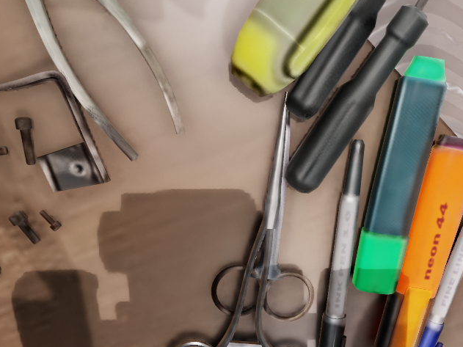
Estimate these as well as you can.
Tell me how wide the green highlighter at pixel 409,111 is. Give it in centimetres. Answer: approximately 2.3 centimetres
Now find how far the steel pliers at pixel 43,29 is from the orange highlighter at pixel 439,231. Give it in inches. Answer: approximately 7.9 inches
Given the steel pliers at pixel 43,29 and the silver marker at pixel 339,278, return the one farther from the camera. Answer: the silver marker
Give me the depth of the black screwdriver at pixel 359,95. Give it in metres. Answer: approximately 0.222 metres
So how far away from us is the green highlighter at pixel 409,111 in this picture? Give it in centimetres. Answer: approximately 23.1 centimetres
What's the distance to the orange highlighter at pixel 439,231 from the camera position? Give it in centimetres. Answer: approximately 25.4 centimetres
